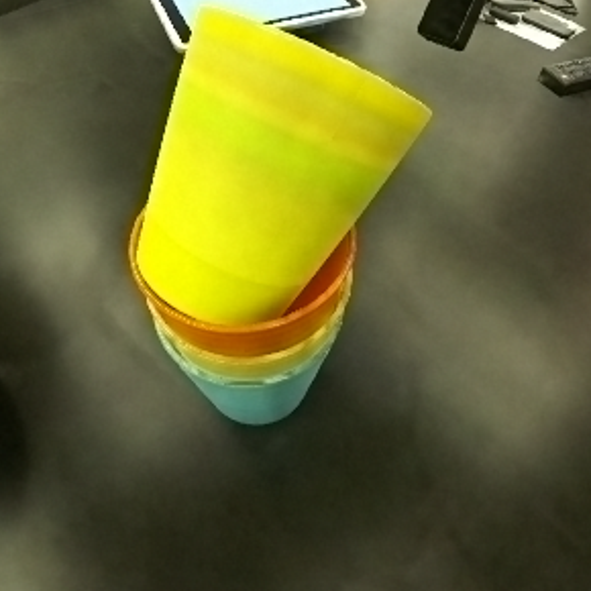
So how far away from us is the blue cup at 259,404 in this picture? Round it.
8in
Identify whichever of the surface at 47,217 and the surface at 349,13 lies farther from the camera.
the surface at 349,13
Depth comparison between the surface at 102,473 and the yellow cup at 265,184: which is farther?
the surface at 102,473
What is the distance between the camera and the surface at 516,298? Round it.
11in
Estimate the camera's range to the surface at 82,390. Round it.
10in
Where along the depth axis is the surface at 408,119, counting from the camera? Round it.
4in
